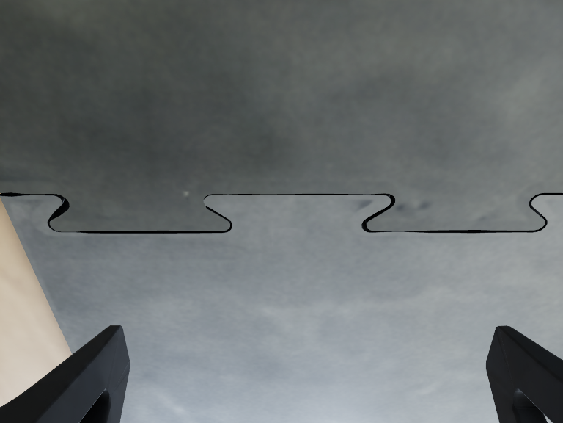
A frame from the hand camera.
my fingertips and pixel <145, 153>: how far apart?
[1] 26 cm
[2] 9 cm
[3] 18 cm
[4] 13 cm
[2] 9 cm
In the wrist view, how should the gripper be shifted to sit in line with pixel <26, 22>?
[1] right by 8 cm, up by 6 cm
[2] left by 8 cm, up by 6 cm
[3] left by 8 cm, down by 6 cm
[4] right by 8 cm, down by 6 cm
[2] left by 8 cm, up by 6 cm
Say the move that gets the fingers lined up with pixel <187, 70>.
[1] left by 3 cm, down by 5 cm
[2] left by 3 cm, up by 5 cm
[3] right by 3 cm, down by 5 cm
[4] right by 3 cm, up by 5 cm
[2] left by 3 cm, up by 5 cm
Report the distance pixel <187, 70> lies ahead of the fingertips along the gripper's heading.
[1] 4 cm
[2] 6 cm
[3] 10 cm
[4] 2 cm
[2] 6 cm
How far ahead of the fingertips, along the gripper's axis, is pixel <26, 22>?
[1] 3 cm
[2] 1 cm
[3] 6 cm
[3] 6 cm
